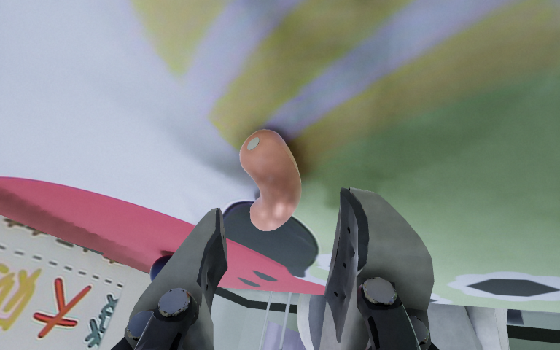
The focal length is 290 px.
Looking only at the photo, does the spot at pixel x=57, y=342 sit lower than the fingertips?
Yes.
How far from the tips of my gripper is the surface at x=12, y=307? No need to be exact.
16 in.
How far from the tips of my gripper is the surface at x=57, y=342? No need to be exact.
17 in.
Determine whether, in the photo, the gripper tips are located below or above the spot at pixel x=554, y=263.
Above.
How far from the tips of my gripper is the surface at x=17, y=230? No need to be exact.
16 in.
